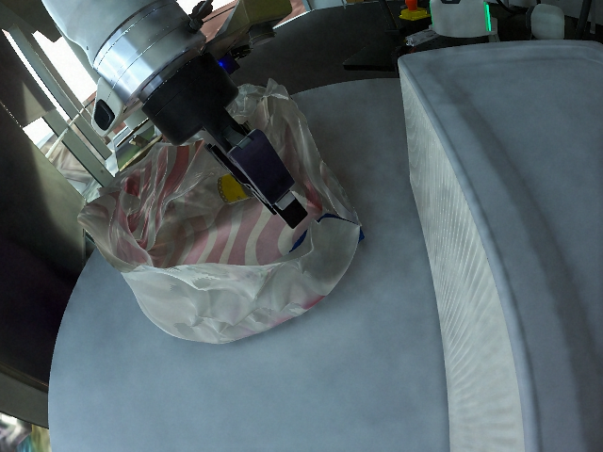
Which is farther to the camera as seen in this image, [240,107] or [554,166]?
[240,107]

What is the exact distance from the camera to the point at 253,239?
388 millimetres

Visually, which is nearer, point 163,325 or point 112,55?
point 112,55

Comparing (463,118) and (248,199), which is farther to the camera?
(248,199)

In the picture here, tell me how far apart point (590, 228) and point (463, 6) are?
2.194 feet

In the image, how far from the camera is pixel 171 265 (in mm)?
421

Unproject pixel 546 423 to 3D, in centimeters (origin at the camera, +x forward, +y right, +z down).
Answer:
(5.2, 7.5, 6.1)

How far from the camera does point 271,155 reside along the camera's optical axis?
20.4cm

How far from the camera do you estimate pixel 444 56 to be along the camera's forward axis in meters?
0.209

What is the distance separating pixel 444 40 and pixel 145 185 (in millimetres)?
749

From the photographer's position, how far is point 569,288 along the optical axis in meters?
0.077

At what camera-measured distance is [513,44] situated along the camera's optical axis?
0.191 metres

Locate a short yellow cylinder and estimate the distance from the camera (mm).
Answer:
[230,190], 422 mm

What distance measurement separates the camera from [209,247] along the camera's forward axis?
41.3cm

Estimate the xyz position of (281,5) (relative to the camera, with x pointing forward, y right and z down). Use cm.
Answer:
(17.5, -1.5, -16.5)

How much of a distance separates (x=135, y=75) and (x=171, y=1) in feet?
0.225

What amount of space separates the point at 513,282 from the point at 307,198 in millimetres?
318

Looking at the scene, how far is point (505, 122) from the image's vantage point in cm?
14.3
